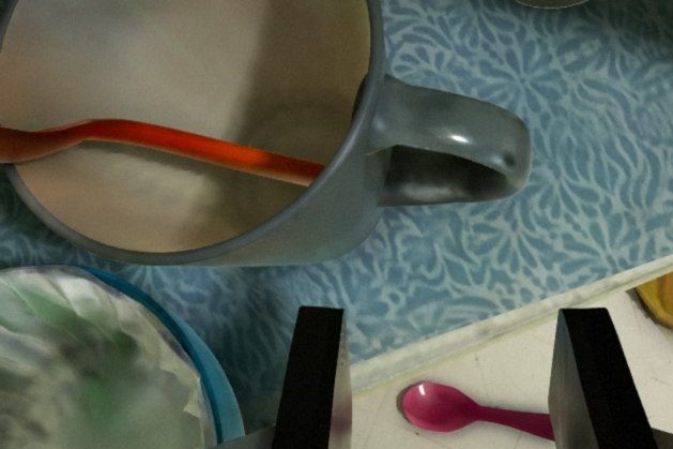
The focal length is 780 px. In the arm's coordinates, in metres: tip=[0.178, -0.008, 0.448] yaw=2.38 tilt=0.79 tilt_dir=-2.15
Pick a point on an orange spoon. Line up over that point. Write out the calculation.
Orange spoon: at (32, 145)
Going straight down, the gripper lands at: (535, 395)
Offset right in the picture ~ -0.092 m
Offset up in the picture ~ 0.046 m
Picture right, in the arm's axes = (cos(yaw), sin(yaw)) = (cos(2.38), sin(2.38)) = (-0.724, 0.690)
Picture up, in the arm's axes = (-sin(yaw), cos(yaw)) = (-0.690, -0.724)
Move = offset right * picture right + offset up * picture up = -0.092 * (-0.724, 0.690) + 0.046 * (-0.690, -0.724) = (0.035, -0.097) m
Goal = tip + move = (0.178, -0.008) + (0.035, -0.097) = (0.213, -0.105) m
Distance to move = sqrt(0.035**2 + (-0.097)**2) = 0.103 m
Lined up already (within 0.02 m)? 0.103 >= 0.02, so no
